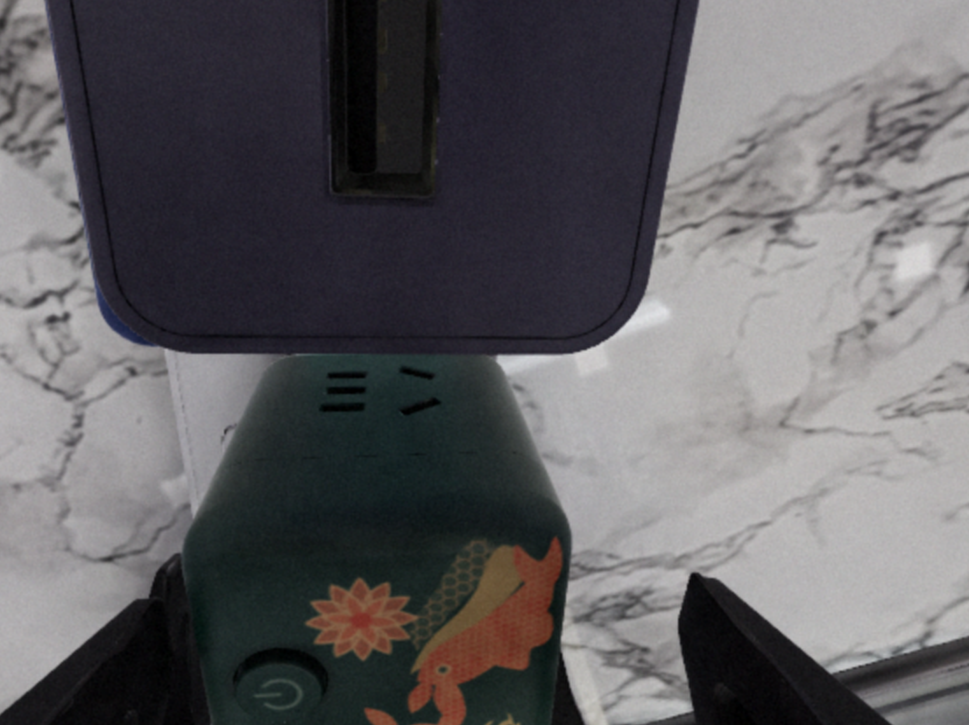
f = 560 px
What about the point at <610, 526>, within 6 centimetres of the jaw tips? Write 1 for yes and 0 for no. 0
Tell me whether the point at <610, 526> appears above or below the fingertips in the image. The point at <610, 526> appears above the fingertips in the image.
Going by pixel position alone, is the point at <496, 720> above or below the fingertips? In the shot, the point at <496, 720> is below the fingertips.
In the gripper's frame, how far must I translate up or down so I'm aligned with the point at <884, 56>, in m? Go 0.086 metres up.
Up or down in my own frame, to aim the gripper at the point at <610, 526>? The gripper should go down.
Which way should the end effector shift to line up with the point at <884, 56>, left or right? Right.
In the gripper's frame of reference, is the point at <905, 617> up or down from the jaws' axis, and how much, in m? Move 0.111 metres down.
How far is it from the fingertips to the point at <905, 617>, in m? approx 0.231 metres
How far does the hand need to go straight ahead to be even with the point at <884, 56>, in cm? Still 9.1 centimetres.
